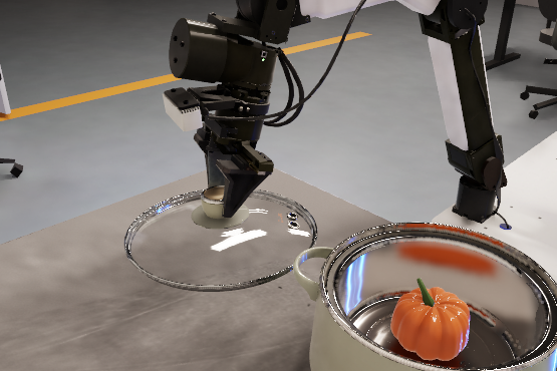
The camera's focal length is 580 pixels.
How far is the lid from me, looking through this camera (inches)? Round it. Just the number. 26
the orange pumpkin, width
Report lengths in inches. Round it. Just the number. 3
